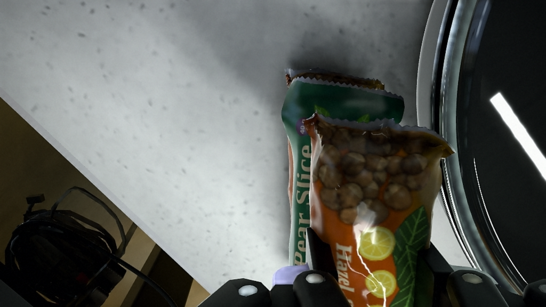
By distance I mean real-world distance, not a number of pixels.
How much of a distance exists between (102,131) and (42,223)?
1.029ft

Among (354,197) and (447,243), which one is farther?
(447,243)

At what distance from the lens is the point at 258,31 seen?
227 mm

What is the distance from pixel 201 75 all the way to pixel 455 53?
124 mm

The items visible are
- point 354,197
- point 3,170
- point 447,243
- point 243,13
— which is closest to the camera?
point 354,197

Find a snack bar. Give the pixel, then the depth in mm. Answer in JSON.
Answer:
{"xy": [379, 247], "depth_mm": 143}

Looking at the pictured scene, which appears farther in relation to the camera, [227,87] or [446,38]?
[227,87]

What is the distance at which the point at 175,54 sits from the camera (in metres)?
0.229

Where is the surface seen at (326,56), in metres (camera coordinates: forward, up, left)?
(0.231, 0.050, -0.027)

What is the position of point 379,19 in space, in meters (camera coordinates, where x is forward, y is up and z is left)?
(0.227, 0.068, -0.054)

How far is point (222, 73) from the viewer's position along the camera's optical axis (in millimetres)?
232

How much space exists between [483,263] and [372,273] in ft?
0.238

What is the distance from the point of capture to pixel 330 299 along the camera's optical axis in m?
0.110

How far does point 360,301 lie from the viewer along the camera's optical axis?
14.9 centimetres

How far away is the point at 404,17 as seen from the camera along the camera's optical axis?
0.227 m

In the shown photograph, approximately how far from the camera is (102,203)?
1.644 feet

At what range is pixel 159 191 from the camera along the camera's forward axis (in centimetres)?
24.6
